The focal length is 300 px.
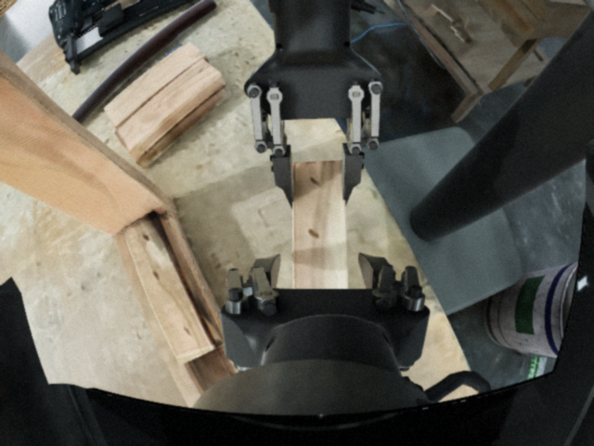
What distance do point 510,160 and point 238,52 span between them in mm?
440

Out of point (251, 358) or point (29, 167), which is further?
point (29, 167)

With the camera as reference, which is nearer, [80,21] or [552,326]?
[80,21]

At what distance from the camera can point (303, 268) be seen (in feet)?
0.792

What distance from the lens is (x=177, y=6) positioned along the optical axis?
442 mm

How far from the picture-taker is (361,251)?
0.331m

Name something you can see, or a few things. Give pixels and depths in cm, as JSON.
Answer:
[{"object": "light wood block", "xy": [134, 139], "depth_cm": 33.1}]

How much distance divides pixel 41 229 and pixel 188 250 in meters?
0.286

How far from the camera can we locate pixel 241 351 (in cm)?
11.7

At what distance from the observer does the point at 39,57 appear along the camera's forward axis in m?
0.480

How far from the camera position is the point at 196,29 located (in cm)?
43.5

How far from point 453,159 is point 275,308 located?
951mm

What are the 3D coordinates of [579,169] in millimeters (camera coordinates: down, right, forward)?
(-287, 1519, 1115)

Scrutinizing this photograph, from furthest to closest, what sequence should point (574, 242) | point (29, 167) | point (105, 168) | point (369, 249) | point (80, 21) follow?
point (574, 242) → point (80, 21) → point (369, 249) → point (105, 168) → point (29, 167)

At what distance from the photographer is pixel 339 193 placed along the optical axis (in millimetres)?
255

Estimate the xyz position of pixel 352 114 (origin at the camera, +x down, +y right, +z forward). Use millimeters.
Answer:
(-71, 36, 189)

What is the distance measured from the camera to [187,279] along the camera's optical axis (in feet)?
0.970

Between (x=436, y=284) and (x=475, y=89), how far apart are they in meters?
0.788
